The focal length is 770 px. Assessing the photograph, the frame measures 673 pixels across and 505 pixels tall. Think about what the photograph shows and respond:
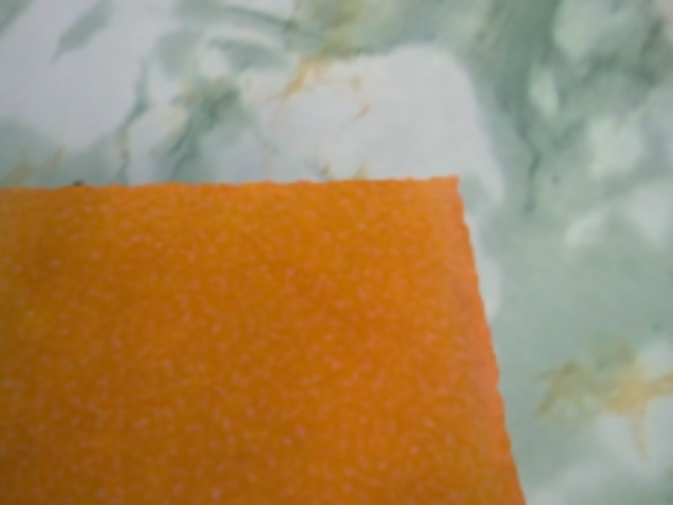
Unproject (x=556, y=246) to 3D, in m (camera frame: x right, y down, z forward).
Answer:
(0.050, -0.002, 0.196)

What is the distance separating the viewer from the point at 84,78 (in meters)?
0.196

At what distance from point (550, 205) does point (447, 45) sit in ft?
0.168

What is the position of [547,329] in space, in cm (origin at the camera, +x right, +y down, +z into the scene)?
(4.6, 1.7, 18.8)

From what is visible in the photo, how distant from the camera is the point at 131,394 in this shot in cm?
9.2

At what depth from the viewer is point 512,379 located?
182 mm

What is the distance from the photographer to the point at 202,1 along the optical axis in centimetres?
20.9

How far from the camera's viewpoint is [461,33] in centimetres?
21.5

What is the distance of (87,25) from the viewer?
20.2cm

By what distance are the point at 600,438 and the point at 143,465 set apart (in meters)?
0.120

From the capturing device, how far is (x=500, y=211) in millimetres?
197

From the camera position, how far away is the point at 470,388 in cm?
9.9

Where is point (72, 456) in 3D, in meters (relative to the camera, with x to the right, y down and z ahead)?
(-0.031, 0.024, 0.088)

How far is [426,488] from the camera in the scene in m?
0.093

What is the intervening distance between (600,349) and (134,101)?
0.126 metres
